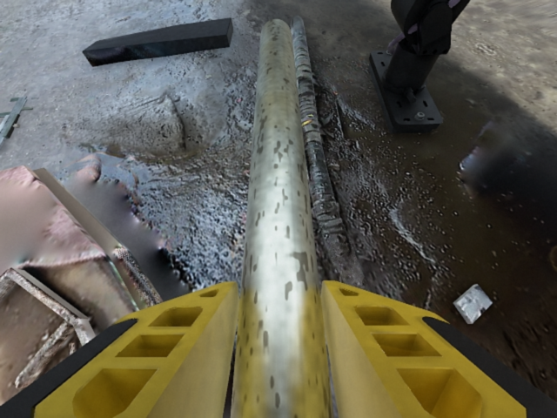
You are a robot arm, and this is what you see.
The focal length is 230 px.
the pale speckled pipe at pixel (x=292, y=374) z-depth: 6.8 cm
the silver vernier caliper at pixel (x=4, y=132) distance from the small white block at pixel (x=470, y=302): 70.1 cm
camera depth of the silver vernier caliper at pixel (x=4, y=132): 37.4 cm
the long black block at pixel (x=223, y=34) distance to camera: 46.2 cm
the small white block at pixel (x=470, y=302) vs point (x=231, y=327) depth delta: 15.3 cm
